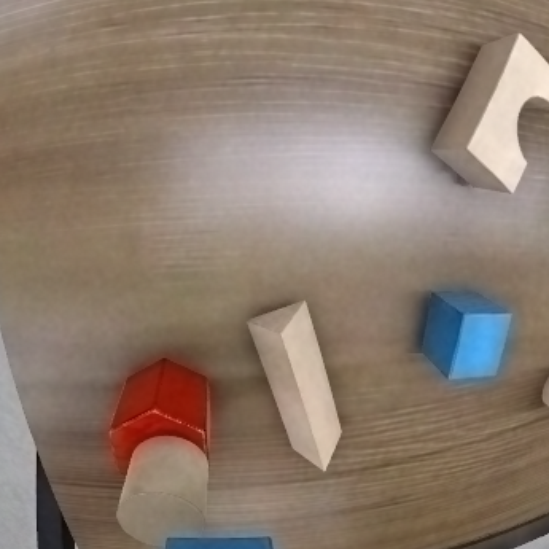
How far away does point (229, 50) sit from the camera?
5.43 inches

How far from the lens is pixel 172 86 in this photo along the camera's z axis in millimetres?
139

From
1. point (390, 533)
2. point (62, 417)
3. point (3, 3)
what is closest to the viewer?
point (3, 3)

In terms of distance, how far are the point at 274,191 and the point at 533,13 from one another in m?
0.171

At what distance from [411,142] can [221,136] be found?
0.079m

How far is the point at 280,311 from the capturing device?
166mm

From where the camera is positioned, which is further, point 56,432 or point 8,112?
point 56,432

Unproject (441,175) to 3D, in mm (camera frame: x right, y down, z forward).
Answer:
(74, -43, 162)

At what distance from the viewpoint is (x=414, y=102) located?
0.153 meters

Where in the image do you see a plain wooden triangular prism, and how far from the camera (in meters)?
[292, 363], 0.151 meters

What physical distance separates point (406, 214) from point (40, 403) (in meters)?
0.195

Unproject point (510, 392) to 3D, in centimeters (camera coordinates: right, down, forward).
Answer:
(14.2, 6.6, 20.2)

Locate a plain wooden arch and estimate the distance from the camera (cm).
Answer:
(489,131), 13.1 cm

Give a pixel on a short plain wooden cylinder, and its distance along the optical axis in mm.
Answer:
[161, 508], 107 mm

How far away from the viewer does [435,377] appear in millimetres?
190

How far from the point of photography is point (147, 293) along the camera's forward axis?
160mm

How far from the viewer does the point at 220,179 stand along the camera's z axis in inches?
5.95

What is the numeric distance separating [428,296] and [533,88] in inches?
4.10

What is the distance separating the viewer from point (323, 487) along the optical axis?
20.2cm

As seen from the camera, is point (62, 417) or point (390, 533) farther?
point (390, 533)

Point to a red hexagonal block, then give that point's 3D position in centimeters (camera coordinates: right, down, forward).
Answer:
[147, 408], at (-4.5, 4.8, 13.2)
